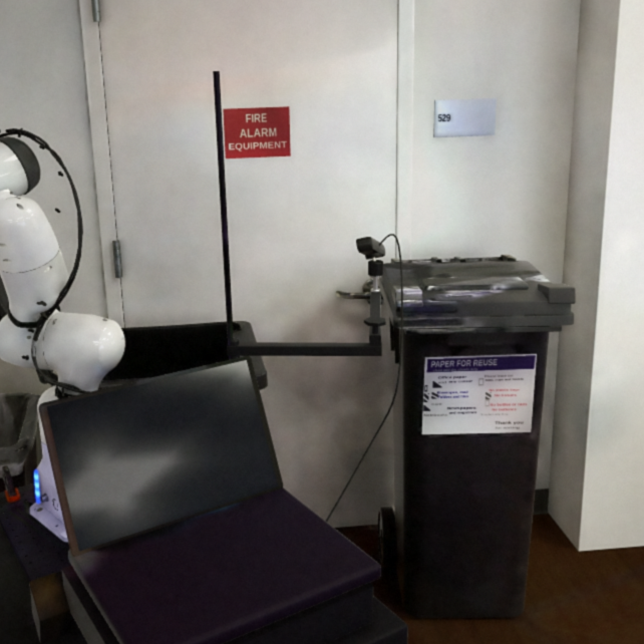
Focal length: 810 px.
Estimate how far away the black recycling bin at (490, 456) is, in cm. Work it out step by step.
Real size ~ 110.0 cm
Edges: (457, 617), (490, 256)
Apparent size = sqrt((490 - 457)**2 + (617 - 256)**2) = 363 px
Distance from the camera = focal length * real size / apparent size = 810 * 110.0 / 363 = 245.5 cm
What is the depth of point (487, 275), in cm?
237.5
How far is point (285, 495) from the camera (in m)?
1.372
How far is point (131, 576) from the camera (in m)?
1.166
